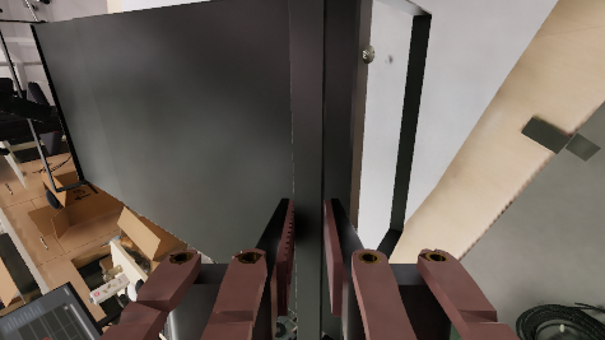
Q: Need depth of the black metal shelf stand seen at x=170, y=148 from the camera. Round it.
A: Its depth is about 10 in.
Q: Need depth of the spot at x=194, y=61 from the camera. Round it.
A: Its depth is about 7 in.
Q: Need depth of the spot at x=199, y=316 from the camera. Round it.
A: Its depth is about 3 in.
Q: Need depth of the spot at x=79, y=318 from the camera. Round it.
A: Its depth is about 59 in.
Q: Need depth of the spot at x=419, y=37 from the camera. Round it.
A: Its depth is about 9 in.
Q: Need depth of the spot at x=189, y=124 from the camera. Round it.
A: Its depth is about 9 in.
